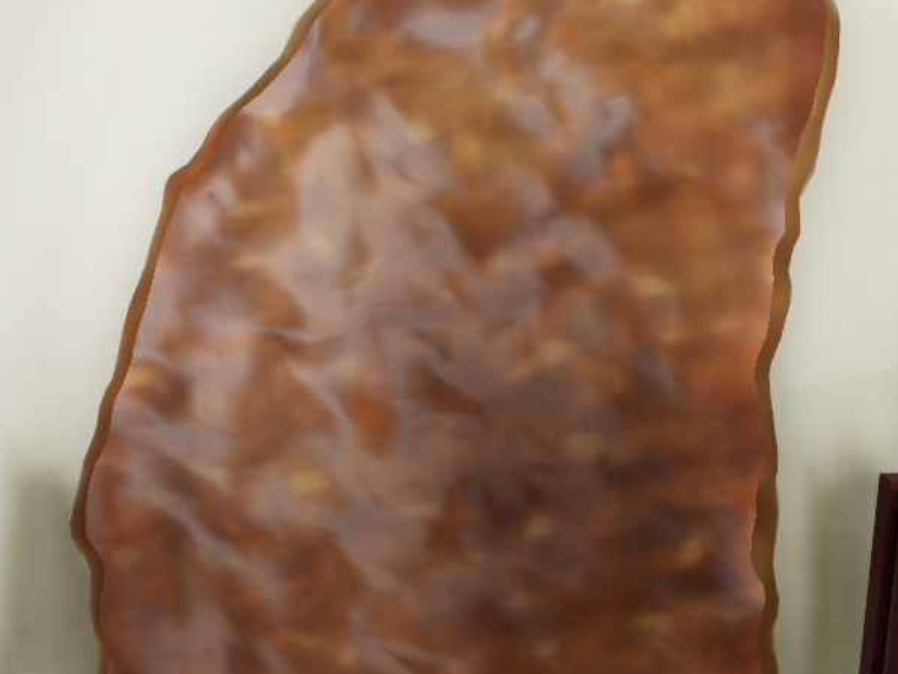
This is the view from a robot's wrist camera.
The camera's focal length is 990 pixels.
With the gripper as reference, the spot at column 815, row 18 sits to the right.
The remaining forward travel before the fingers are even with the spot at column 815, row 18 is 0.7 inches.
The horizontal offset in the image from the tool tip to the spot at column 522, row 540 is 0.4 inches right.
The lateral shift required before the jaws line up with the spot at column 338, row 231 is 0.2 inches left.
Along the gripper's pointing direction, the spot at column 338, row 231 lies ahead of the fingertips by 0.5 inches.
